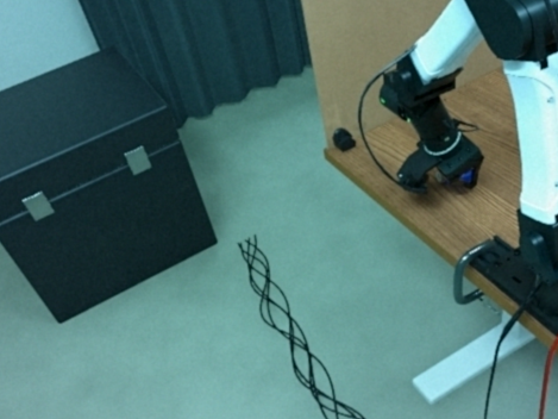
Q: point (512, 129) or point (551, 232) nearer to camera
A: point (551, 232)
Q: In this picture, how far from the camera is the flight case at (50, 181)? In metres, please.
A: about 1.7 m
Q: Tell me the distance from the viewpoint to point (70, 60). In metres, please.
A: about 2.5 m
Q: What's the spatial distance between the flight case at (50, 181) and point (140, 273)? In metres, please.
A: about 0.5 m
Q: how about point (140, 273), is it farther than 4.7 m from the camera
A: no
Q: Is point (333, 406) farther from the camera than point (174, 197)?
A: no
